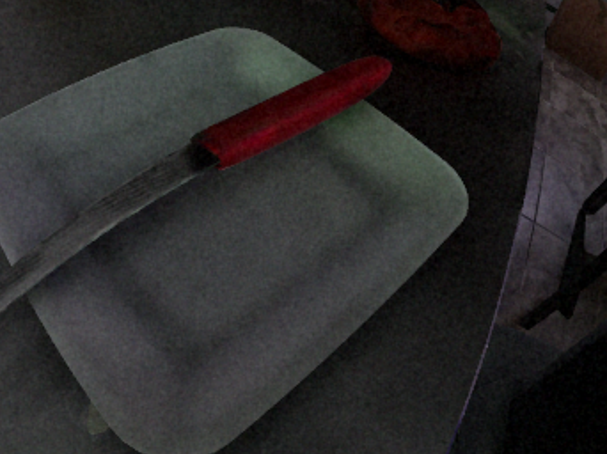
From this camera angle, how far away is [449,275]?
0.164 m

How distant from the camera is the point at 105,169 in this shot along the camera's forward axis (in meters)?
0.153

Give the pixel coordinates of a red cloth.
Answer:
(439,41)

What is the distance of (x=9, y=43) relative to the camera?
0.206m

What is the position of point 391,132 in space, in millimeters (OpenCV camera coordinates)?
(36, -39, 174)

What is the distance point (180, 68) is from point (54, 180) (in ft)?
0.253

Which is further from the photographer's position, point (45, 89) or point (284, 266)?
point (45, 89)

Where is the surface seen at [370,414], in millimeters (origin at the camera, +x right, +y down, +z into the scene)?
(21, 59, 127)

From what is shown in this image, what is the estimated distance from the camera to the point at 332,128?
0.181 meters

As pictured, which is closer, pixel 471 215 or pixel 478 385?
pixel 471 215

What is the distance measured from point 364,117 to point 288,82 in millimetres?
40

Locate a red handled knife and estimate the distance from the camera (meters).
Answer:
[313, 109], 0.154 meters

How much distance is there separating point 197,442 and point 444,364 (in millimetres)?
89

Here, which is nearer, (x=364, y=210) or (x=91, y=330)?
(x=91, y=330)

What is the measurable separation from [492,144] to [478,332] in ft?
0.384

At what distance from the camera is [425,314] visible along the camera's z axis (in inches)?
5.98

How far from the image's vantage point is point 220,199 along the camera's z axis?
0.508 feet

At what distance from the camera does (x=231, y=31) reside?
0.653 feet

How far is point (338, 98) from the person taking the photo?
161mm
